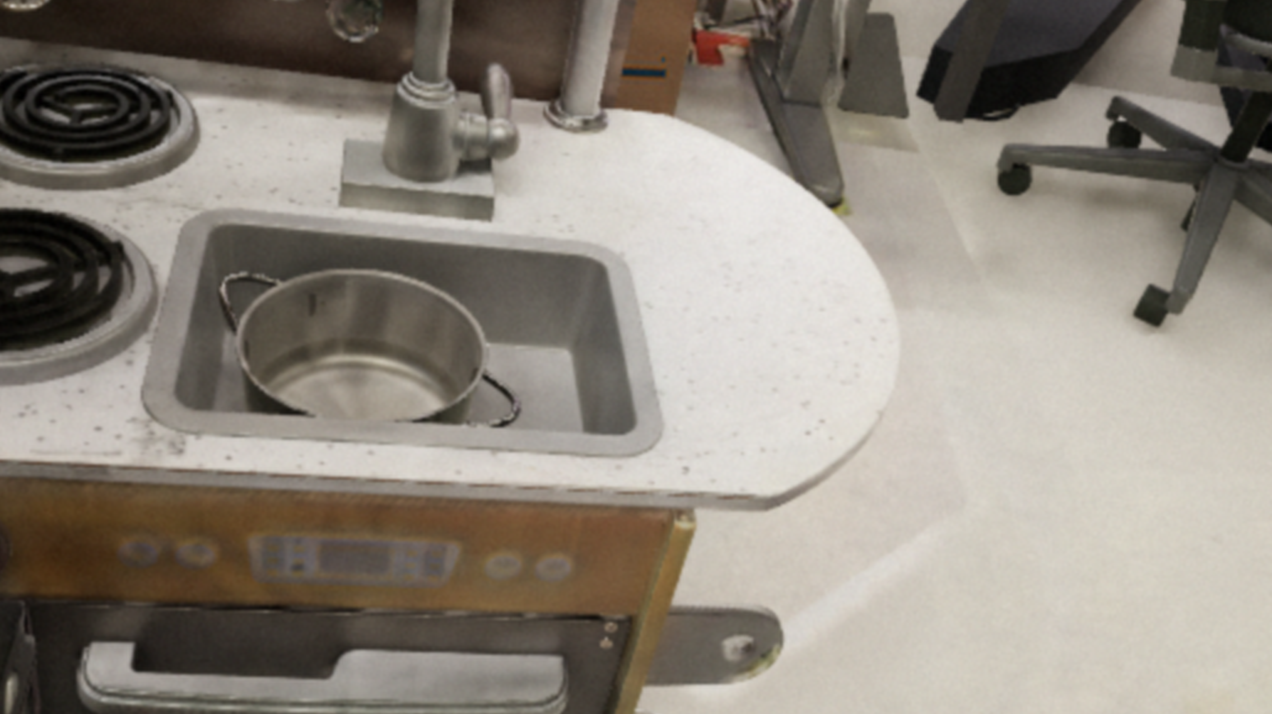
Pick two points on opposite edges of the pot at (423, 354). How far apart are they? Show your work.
Physical size: about 13.1 cm
Opposite edges: (235, 337), (489, 351)
Size in pixels = sqrt((489 - 235)^2 + (351 - 337)^2) = 254 px
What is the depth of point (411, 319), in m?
0.744
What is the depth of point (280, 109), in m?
0.840
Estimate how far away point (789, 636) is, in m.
1.334
